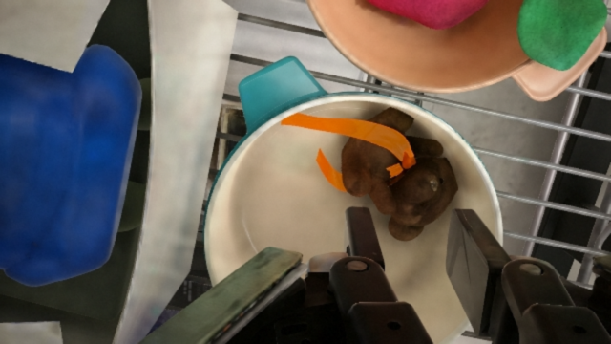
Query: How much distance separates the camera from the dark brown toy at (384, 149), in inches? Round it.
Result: Roughly 10 inches
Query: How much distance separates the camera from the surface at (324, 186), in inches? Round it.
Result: Roughly 11 inches
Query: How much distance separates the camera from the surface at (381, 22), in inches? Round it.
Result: Roughly 10 inches
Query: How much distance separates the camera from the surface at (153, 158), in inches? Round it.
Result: Roughly 6 inches
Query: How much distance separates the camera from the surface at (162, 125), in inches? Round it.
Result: Roughly 6 inches
